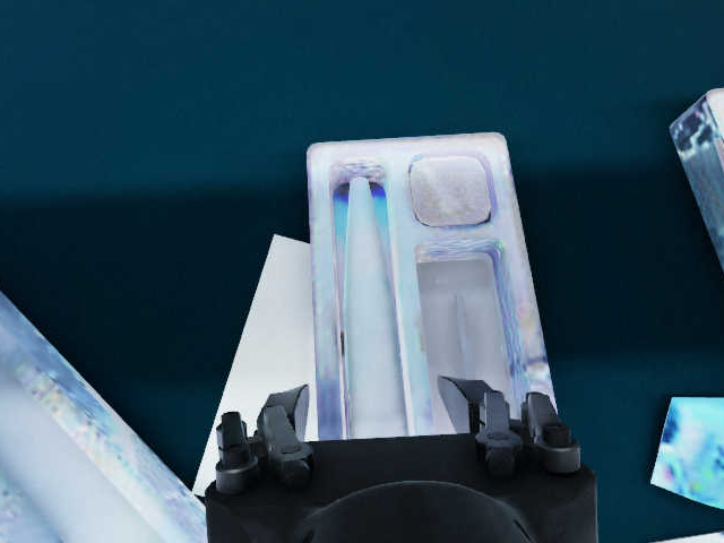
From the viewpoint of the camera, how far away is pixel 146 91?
0.300 metres

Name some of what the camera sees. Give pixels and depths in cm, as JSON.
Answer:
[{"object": "light blue flat packet", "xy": [698, 438], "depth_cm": 23.2}, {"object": "white plastic tray", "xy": [353, 203], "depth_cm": 24.8}]

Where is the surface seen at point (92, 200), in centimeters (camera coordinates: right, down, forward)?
(-16.3, -4.3, 27.6)

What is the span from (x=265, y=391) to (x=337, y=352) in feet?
0.172

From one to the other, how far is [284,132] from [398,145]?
0.082m

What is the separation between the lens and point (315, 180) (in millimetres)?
244

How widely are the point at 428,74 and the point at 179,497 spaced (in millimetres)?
283

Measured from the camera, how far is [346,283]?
235mm

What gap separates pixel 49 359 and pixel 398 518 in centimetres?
22.7

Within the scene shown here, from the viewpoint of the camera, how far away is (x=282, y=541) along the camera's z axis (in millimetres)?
93

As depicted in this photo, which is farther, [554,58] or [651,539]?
[554,58]

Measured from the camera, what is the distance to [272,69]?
306mm

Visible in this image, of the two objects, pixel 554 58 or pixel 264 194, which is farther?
pixel 554 58

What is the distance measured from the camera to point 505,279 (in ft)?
0.780

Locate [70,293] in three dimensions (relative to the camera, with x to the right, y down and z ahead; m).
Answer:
(-0.165, 0.012, 0.258)

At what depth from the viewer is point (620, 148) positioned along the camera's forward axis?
0.291 metres

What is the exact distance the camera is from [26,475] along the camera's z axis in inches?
8.95

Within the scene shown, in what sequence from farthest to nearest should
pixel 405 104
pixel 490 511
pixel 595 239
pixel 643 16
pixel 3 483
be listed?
1. pixel 643 16
2. pixel 405 104
3. pixel 595 239
4. pixel 3 483
5. pixel 490 511
